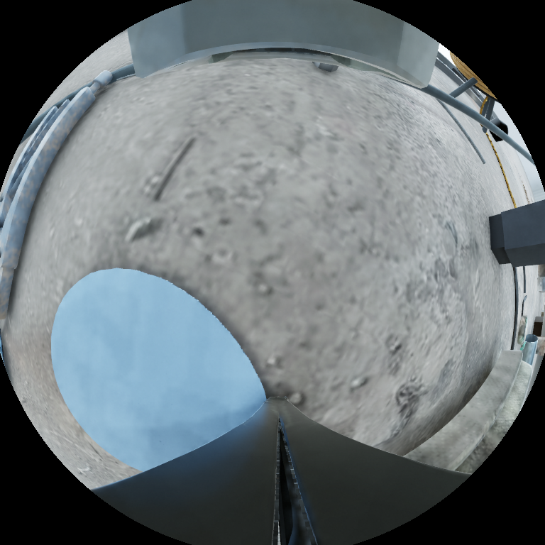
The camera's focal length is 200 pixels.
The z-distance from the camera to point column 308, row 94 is 8.1cm.
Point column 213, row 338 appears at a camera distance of 6.4cm.
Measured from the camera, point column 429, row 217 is 8.8cm away.
